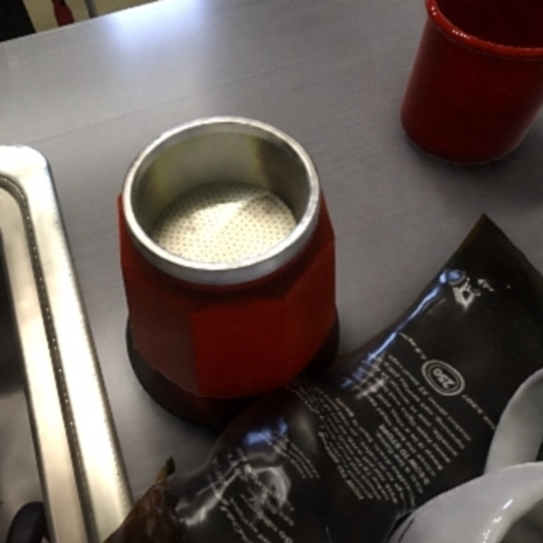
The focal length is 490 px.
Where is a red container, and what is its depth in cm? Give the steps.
Pixel: (182, 344)
Endpoints: (128, 314), (335, 302)
Apparent size = sqrt((335 - 128)^2 + (314 - 302)^2) = 207 px
Actual size: about 8.8 cm
Depth = focal length * actual size / apparent size = 490 * 8.8 / 207 = 20.8 cm
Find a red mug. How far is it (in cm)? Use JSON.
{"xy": [481, 61], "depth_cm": 25.8}
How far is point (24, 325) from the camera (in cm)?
28.8
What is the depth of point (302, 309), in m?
0.19
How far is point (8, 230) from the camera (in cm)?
31.8
